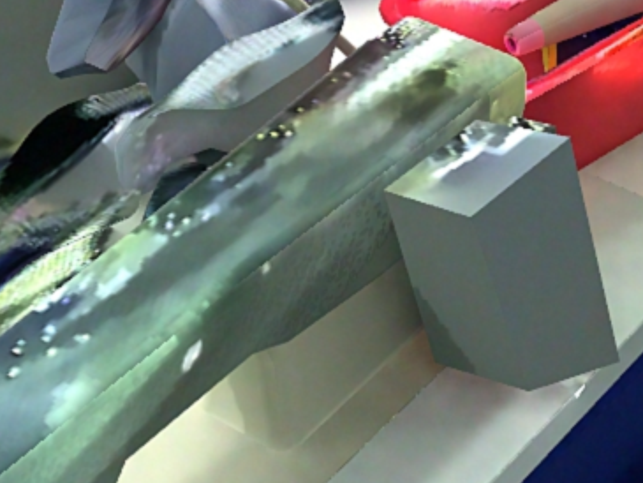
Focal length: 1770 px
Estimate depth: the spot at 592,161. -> I'd say 1.66 metres.
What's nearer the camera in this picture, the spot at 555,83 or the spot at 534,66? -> The spot at 555,83, it seems.
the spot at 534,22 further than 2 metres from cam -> No.
